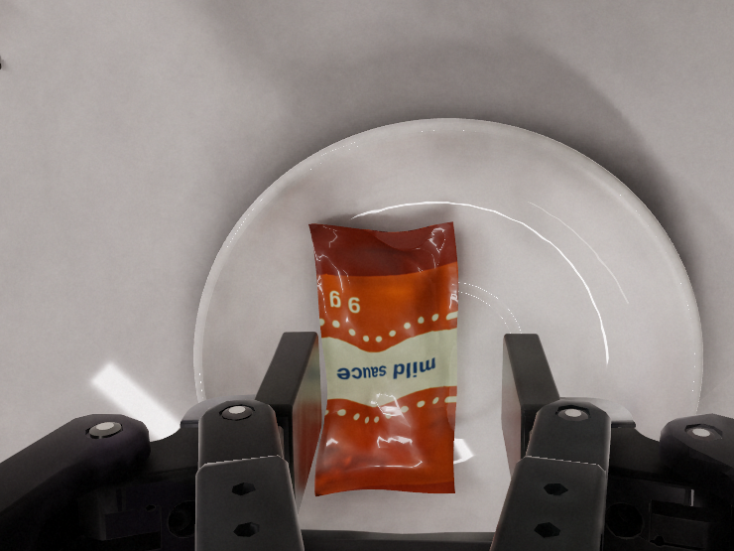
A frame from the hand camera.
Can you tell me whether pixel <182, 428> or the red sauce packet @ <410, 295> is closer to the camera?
pixel <182, 428>
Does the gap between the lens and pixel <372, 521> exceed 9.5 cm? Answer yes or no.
yes
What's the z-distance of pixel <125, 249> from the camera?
23.0 cm
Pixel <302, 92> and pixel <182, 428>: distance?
9.6 cm
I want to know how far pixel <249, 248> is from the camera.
21.0 cm
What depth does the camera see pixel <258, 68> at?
21.4 cm
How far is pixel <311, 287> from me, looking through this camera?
22.3 cm
